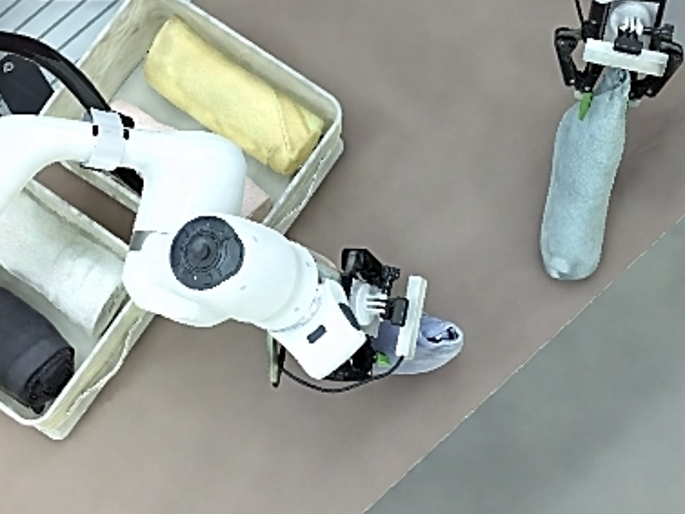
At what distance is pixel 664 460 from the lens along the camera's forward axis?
8.156 ft

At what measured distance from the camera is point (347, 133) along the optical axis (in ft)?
5.556

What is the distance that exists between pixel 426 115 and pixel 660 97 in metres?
0.284

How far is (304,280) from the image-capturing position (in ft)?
4.277

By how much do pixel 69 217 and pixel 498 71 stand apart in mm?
544

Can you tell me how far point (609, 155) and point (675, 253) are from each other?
1.078m

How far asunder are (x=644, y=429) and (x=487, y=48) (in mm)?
1031

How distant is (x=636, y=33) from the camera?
1.391 m

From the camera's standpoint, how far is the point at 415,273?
165.7 centimetres

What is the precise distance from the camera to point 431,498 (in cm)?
247.9

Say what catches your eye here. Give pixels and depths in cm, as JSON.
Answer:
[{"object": "blue-gray towel", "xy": [575, 149], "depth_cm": 155.6}, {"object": "yellow rolled towel", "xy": [171, 68], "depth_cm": 161.5}, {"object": "dark gray rolled towel", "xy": [20, 335], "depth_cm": 156.3}]

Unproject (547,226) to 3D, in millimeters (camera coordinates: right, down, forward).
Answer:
(238, -36, 1622)

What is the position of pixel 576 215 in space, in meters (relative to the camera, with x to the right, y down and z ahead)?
(0.265, -0.047, 1.582)

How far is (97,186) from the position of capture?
1679mm

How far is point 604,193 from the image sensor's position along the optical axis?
1574 mm
